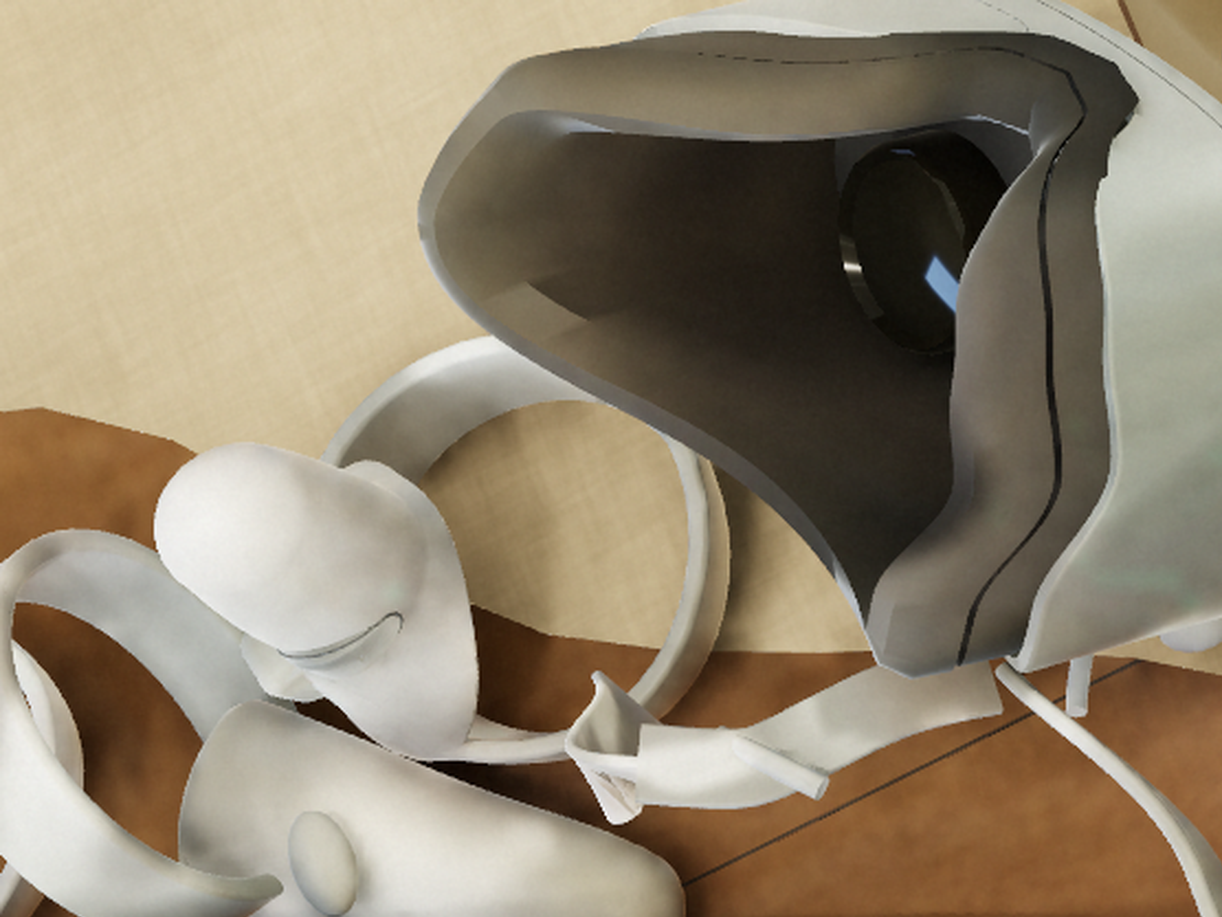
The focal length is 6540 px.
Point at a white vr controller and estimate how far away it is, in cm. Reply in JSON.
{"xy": [335, 601], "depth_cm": 133.4}
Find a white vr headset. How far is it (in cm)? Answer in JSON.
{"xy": [869, 253], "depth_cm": 136.6}
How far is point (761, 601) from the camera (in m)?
1.400
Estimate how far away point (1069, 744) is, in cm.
137.2
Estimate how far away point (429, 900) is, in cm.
137.2
